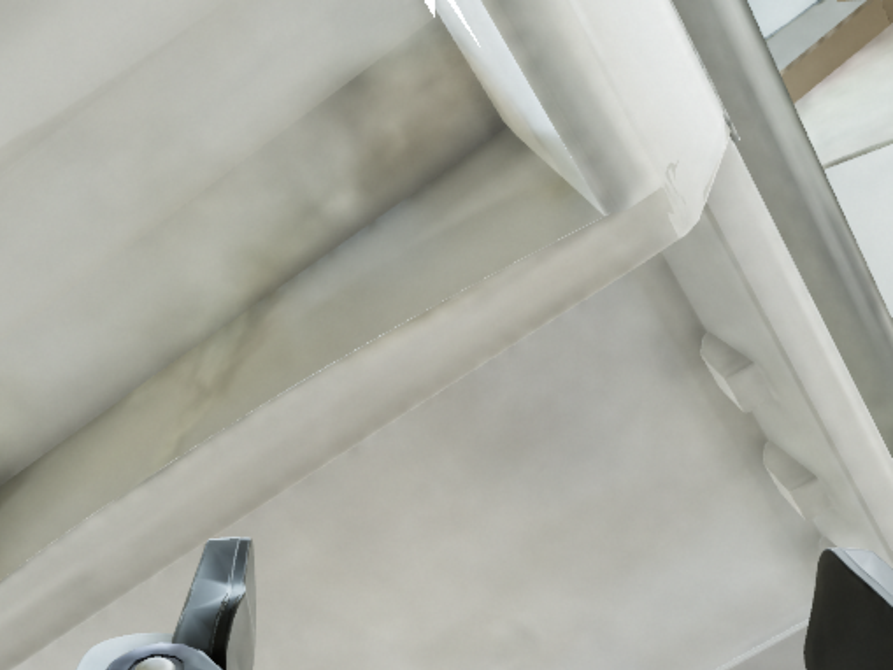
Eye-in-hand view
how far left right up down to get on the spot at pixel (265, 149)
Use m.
0.057 metres left, 0.062 metres up
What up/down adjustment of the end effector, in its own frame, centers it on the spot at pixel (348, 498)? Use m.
0.084 metres down
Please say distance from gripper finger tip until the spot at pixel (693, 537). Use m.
0.320 metres
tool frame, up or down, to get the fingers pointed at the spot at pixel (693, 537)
Down
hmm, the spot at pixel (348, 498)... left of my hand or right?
Left
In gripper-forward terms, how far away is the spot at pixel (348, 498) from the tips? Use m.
0.251 metres
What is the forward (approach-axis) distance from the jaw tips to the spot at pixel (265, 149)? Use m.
0.219 metres
